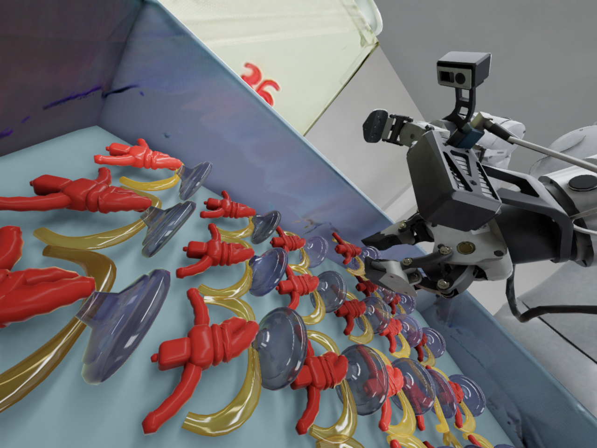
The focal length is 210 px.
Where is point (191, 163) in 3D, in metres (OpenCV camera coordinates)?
(-0.097, -0.056, 0.195)

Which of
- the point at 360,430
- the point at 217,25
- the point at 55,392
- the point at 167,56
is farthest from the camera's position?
the point at 217,25

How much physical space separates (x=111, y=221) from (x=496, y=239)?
0.883 feet

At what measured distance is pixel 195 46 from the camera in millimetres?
154

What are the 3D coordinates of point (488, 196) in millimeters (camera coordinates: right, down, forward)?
(103, -15, 116)

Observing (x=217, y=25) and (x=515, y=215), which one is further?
(x=217, y=25)

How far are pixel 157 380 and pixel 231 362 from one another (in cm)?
3.3

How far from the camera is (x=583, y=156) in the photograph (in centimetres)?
45.9

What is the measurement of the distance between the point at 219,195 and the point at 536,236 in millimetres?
267

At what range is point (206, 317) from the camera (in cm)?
9.7

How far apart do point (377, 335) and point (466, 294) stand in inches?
11.17

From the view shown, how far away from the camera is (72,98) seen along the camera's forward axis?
126 mm

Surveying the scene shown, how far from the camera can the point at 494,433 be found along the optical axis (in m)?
0.270

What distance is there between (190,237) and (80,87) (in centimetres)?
10.8

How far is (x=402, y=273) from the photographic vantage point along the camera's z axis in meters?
0.204

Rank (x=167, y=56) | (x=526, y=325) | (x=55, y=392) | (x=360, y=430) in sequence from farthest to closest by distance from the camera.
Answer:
(x=526, y=325)
(x=167, y=56)
(x=360, y=430)
(x=55, y=392)

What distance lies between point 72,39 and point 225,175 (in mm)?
119

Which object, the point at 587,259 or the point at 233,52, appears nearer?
the point at 587,259

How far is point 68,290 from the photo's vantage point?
0.064 m

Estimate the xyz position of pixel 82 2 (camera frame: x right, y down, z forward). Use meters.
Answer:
(-0.099, -0.102, 0.098)

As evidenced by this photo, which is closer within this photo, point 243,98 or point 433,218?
point 433,218

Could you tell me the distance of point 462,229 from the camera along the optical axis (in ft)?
0.422

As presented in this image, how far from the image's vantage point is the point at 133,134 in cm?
17.3
